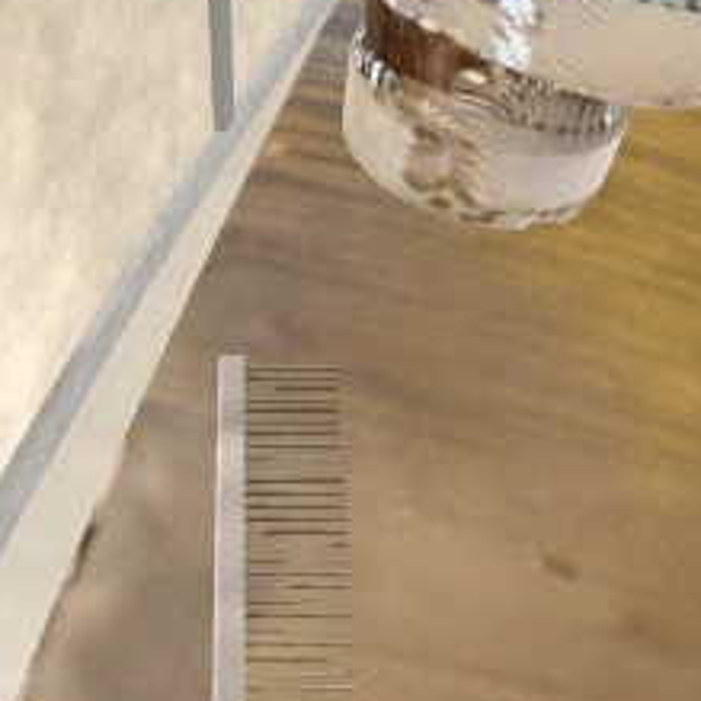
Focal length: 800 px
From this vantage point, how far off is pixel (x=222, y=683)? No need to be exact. 0.14 m
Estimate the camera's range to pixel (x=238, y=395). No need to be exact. 0.18 m
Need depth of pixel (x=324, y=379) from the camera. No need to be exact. 0.19 m
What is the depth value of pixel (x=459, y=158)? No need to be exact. 0.22 m
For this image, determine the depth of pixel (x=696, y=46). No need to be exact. 0.17 m
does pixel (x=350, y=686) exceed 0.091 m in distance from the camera yes
